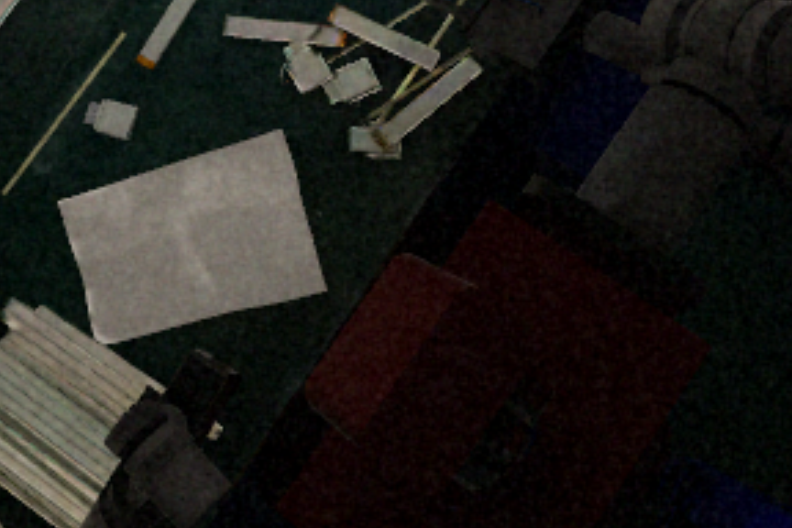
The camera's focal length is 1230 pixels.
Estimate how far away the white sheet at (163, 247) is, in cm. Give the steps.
Actual size ≈ 26.8 cm
Endpoints: (79, 270), (304, 209)
Size in the image = √((304 - 79)² + (270 - 209)²) = 233 px
Distance = focal length · actual size / size in the image = 1230 · 26.8 / 233 = 141.5 cm
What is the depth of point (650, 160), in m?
0.902
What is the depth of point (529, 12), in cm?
123.0
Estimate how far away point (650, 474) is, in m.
1.688
